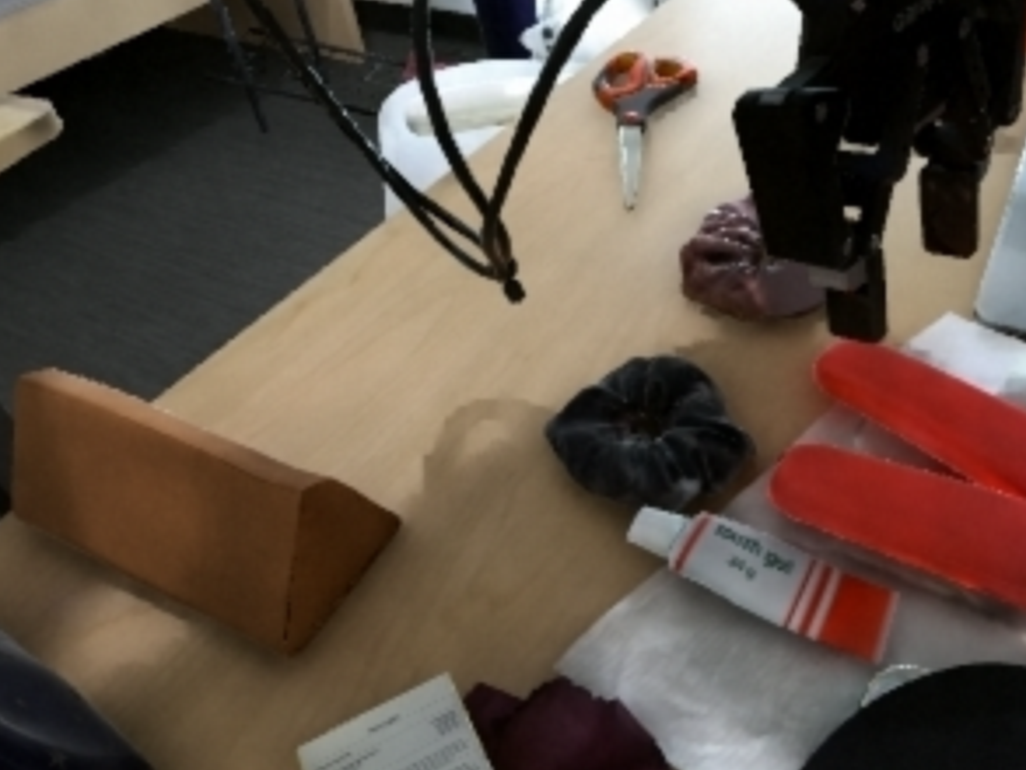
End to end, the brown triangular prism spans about 165 millimetres.
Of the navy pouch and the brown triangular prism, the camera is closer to the navy pouch.
